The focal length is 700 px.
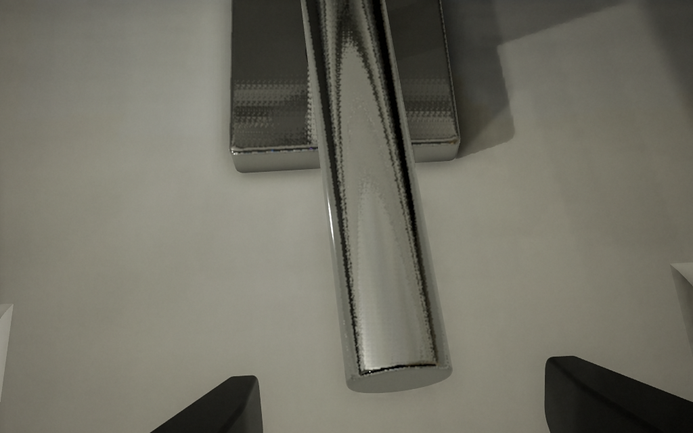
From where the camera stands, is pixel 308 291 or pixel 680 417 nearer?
pixel 680 417

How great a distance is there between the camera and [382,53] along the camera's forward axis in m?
0.137

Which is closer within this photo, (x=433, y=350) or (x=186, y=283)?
(x=433, y=350)

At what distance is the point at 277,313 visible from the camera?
18.3 centimetres

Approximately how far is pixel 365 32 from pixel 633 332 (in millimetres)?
105

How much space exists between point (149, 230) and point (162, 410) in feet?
0.160

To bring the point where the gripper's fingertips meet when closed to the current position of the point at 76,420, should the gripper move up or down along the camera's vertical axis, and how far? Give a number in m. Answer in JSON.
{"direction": "down", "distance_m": 0.022}

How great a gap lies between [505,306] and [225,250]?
0.249 feet

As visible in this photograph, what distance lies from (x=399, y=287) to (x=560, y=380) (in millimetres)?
29

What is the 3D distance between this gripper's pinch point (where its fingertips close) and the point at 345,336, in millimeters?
15

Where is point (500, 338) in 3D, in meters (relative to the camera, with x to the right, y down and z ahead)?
(0.039, 0.031, 0.180)

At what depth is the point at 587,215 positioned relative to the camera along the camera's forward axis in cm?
19.3

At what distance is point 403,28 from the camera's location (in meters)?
0.207

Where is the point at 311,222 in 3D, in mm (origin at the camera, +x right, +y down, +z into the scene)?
(-10, 2, 193)

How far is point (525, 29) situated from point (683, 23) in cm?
4.9

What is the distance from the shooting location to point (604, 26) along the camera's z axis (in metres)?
0.218

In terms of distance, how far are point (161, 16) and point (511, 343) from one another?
145 mm

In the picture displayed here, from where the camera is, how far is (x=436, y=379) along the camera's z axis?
119 millimetres

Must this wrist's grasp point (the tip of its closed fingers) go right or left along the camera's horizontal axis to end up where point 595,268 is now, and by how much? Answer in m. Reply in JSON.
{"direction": "right", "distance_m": 0.058}

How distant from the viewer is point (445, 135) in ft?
0.630

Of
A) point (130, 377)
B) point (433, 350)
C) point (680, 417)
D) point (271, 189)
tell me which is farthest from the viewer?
point (271, 189)

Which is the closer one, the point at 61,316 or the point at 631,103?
the point at 61,316

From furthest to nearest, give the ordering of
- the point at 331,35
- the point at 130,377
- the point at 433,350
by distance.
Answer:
1. the point at 130,377
2. the point at 331,35
3. the point at 433,350

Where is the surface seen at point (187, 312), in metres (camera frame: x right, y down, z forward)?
(-0.042, 0.025, 0.184)

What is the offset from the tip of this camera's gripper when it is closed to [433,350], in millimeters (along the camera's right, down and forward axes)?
(5, -7, 4)

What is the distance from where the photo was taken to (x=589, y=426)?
0.089m

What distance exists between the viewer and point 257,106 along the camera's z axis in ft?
0.641
